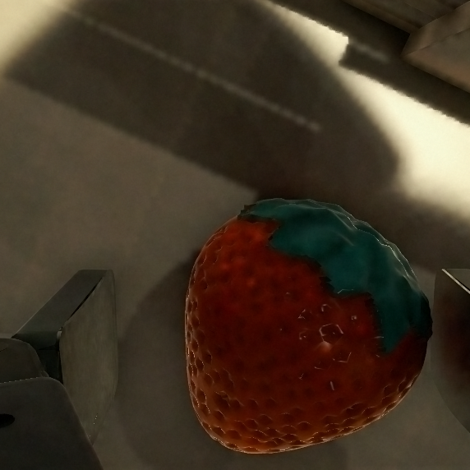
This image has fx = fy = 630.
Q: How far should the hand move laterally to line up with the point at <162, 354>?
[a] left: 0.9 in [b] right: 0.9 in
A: [a] left: 0.9 in
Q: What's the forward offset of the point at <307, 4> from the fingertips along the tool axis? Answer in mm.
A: 18 mm
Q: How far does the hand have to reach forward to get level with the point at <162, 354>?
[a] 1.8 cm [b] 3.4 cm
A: [a] 1.8 cm
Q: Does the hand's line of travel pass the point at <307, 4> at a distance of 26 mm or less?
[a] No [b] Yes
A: [a] No
